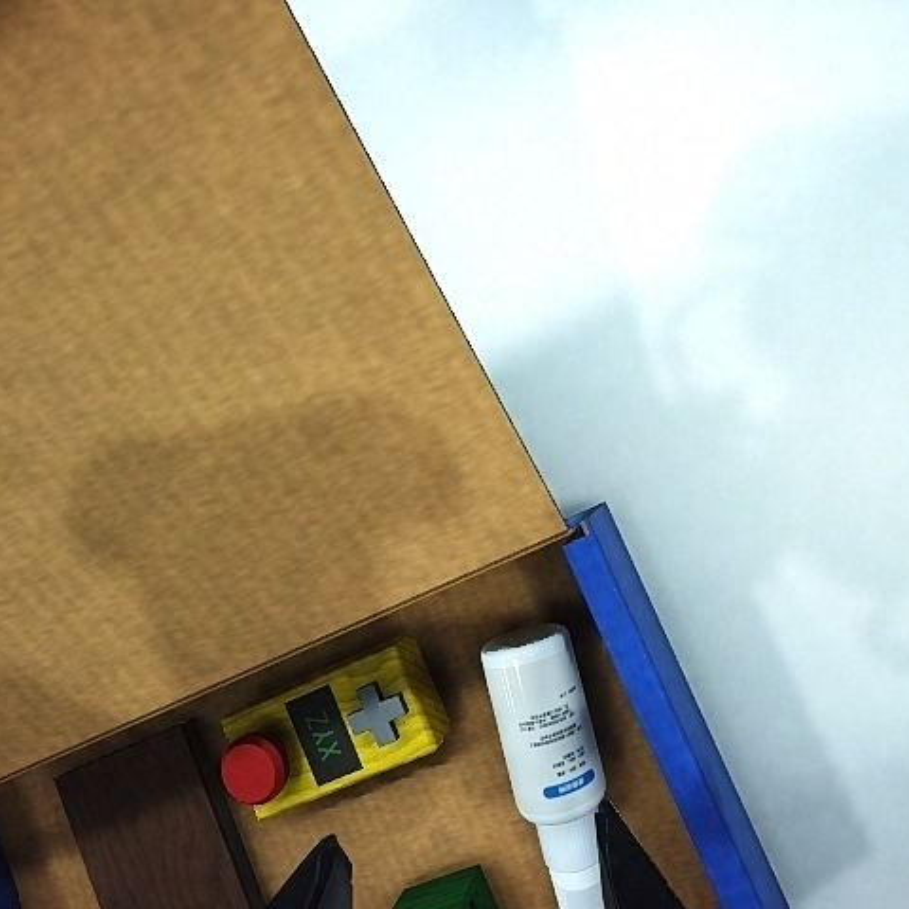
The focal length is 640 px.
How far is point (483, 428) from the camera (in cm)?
13.9
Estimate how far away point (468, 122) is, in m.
0.231
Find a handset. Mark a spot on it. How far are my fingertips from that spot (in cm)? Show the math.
Where the fingertips would meet: pixel (477, 852), depth: about 9.6 cm
Handset: pixel (360, 714), depth: about 21.0 cm
Ahead = object depth - fingertip depth = 21.0 - 9.6 = 11.4 cm
Right of the fingertips: about -4.9 cm
Down from the fingertips: about 2.6 cm
Distance = sqrt(ahead^2 + right^2 + down^2) = sqrt(11.4^2 + (-4.9)^2 + 2.6^2) = 12.7 cm
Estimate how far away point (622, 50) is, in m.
0.221
